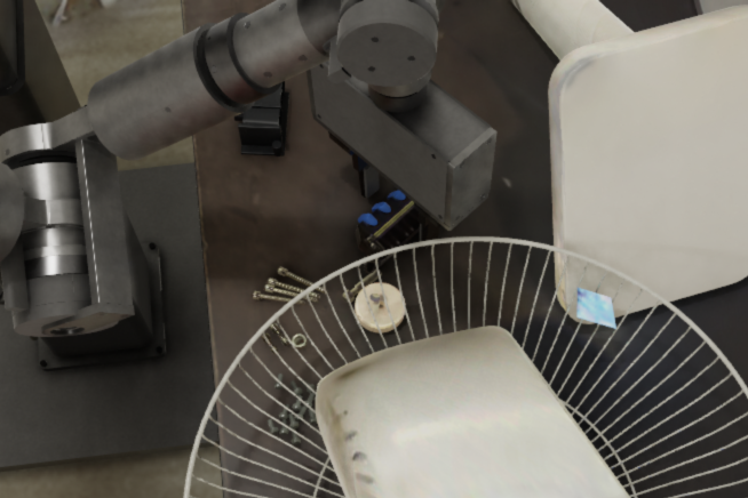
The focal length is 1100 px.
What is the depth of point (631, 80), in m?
0.765
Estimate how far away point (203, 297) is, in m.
1.749
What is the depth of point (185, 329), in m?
1.731
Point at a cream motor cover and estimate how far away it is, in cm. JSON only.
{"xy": [466, 420], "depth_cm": 77.6}
